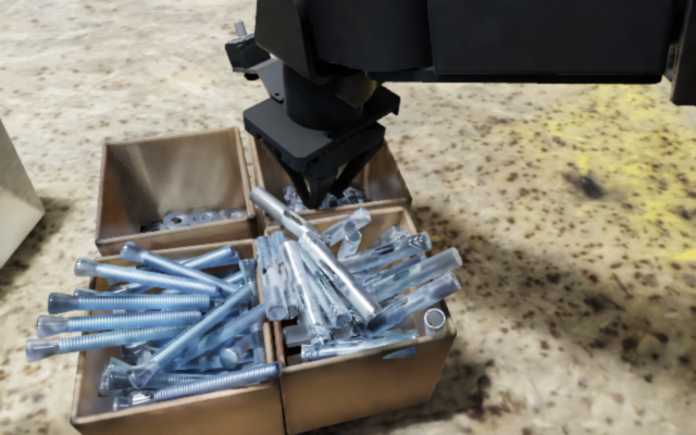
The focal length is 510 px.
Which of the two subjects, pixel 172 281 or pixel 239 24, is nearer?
pixel 172 281

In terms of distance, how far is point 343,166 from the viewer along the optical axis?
0.50 metres

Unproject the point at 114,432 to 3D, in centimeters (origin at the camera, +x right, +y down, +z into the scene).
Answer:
(-13.4, 12.3, 29.6)

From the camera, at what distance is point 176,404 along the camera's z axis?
0.938 ft

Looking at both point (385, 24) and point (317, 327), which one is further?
point (317, 327)

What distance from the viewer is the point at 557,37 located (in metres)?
0.22

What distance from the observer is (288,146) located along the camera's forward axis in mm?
342

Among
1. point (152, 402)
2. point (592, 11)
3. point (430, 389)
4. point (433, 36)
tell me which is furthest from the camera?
point (430, 389)

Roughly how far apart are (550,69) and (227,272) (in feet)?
0.80

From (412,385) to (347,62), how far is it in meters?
0.23

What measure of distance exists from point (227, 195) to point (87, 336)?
0.753ft

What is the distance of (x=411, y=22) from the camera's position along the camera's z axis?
0.25m

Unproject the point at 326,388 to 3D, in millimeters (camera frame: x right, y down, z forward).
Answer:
(-14, 111, 333)

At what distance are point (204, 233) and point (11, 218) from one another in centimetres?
22.1

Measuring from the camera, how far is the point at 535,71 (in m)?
0.23

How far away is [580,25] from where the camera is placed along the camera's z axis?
0.21 meters

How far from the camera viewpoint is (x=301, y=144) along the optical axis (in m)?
0.34
